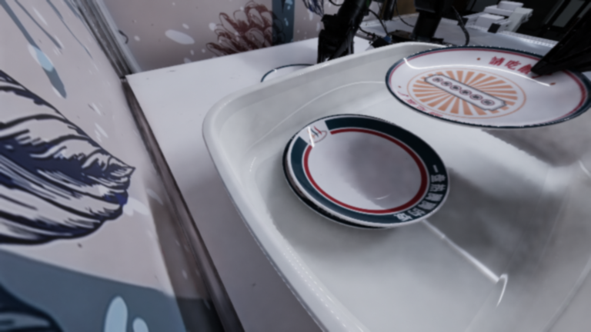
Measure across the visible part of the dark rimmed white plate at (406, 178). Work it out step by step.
Actual size ≈ 17.5 cm
Opposite edges: (287, 151), (449, 191)
Size in the image = √((449 - 287)² + (191 - 151)²) = 167 px
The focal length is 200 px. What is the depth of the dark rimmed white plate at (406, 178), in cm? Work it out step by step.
Depth = focal length · actual size / size in the image = 200 · 17.5 / 167 = 21.0 cm
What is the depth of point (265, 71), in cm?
48.4
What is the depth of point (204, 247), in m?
0.220
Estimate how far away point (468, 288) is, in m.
0.176
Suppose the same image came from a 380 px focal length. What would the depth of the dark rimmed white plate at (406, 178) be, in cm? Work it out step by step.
Depth = focal length · actual size / size in the image = 380 · 17.5 / 167 = 39.8 cm
